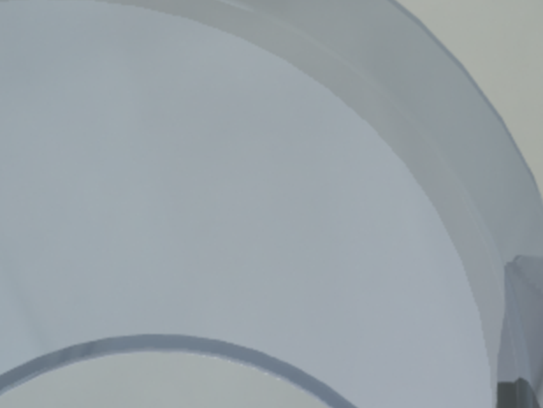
[request] Guess how far pixel column 489, row 11 is from the lens. Reply in plain English.
[reply] Its depth is about 192 millimeters.
[request] Judge whether pixel column 485, row 11 lies more than 80 millimeters away from the camera.
[reply] yes
[request] How far into the scene is pixel column 512, row 125, counting from the camera? Reply in plain English.
[reply] The depth is 182 millimeters.
[request] depth of pixel column 471, row 44
Reply in plain English.
[reply] 189 millimeters, roughly.
[request] Depth of pixel column 521, row 85 from the viewer? Reply in plain English.
[reply] That's 185 millimeters.
[request] What's the spatial distance between pixel column 512, row 125 and pixel column 489, row 11? Reply in plain English.
[reply] About 21 millimeters.
